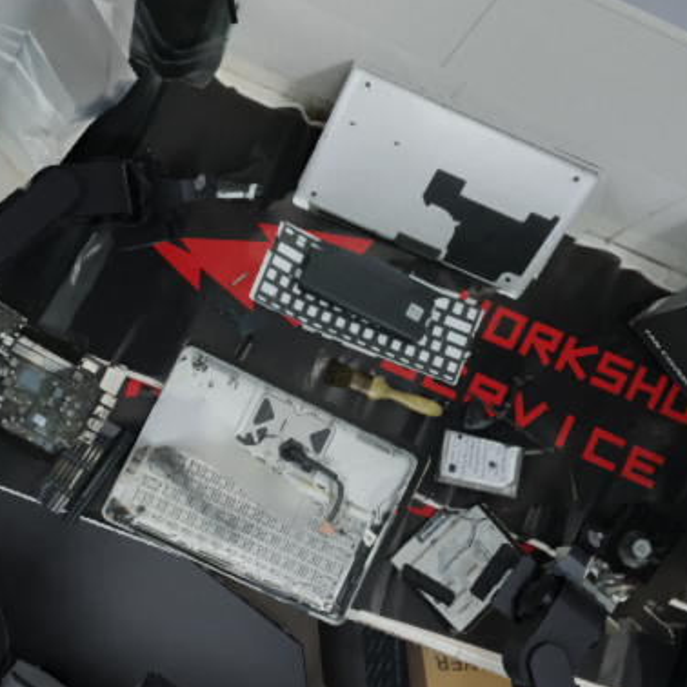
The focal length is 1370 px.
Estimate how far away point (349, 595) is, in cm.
172.3
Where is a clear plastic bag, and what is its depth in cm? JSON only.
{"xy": [59, 77], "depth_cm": 168.6}
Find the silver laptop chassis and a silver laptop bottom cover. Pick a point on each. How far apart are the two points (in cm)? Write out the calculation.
Silver laptop chassis: pixel (266, 518), depth: about 171.1 cm
Silver laptop bottom cover: pixel (426, 155), depth: about 171.4 cm
Difference across the image: about 49.6 cm
Depth difference = 171.4 - 171.1 = 0.3 cm
Straight-line distance = sqrt(difference across the image^2 + depth difference^2) = sqrt(49.6^2 + 0.3^2) = 49.6 cm
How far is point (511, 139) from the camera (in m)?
1.685
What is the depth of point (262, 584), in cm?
170.1
